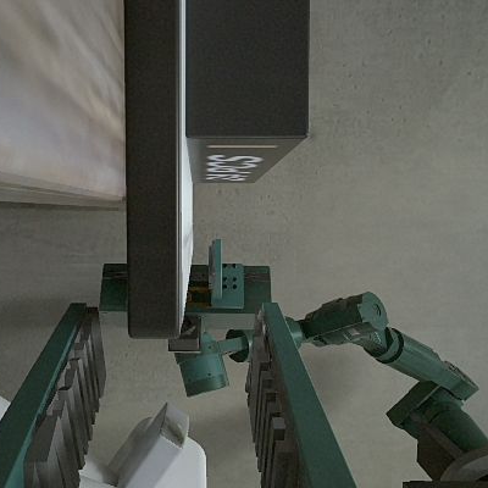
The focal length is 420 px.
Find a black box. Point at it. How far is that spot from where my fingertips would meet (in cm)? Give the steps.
Where the fingertips would meet: pixel (175, 342), depth ≈ 11.2 cm
Black box: pixel (238, 96), depth ≈ 13.2 cm
Ahead = object depth - fingertip depth = 13.2 - 11.2 = 2.0 cm
Right of the fingertips ≈ 1.9 cm
Down from the fingertips ≈ -7.3 cm
Total distance = sqrt(ahead^2 + right^2 + down^2) = sqrt(2.0^2 + 1.9^2 + (-7.3)^2) = 7.8 cm
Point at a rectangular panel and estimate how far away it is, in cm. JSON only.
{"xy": [156, 228], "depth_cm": 9.0}
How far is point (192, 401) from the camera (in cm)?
105.0
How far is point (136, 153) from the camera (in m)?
0.089
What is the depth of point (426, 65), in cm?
100.0
